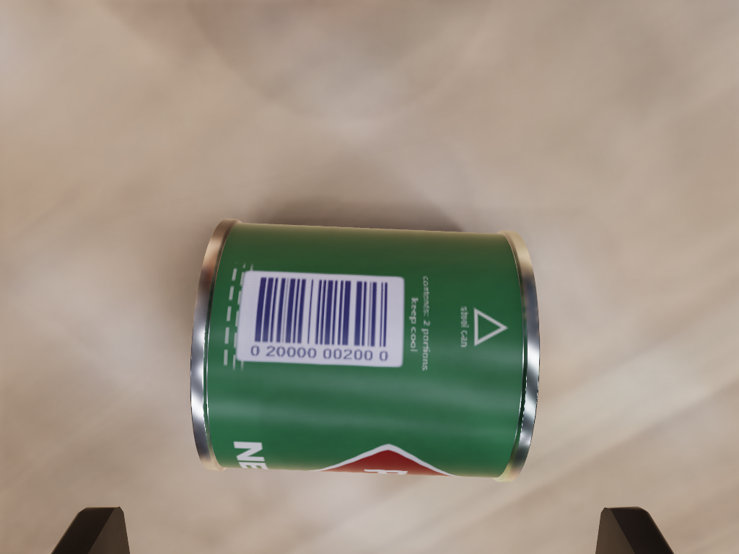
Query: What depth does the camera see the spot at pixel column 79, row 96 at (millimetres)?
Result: Roughly 183 millimetres.
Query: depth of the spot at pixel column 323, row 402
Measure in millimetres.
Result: It's 142 millimetres away.
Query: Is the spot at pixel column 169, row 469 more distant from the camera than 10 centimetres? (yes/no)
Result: Yes.
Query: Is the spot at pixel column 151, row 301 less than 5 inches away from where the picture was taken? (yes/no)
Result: No.
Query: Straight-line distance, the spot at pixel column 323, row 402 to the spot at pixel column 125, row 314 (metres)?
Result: I'd say 0.094 metres.
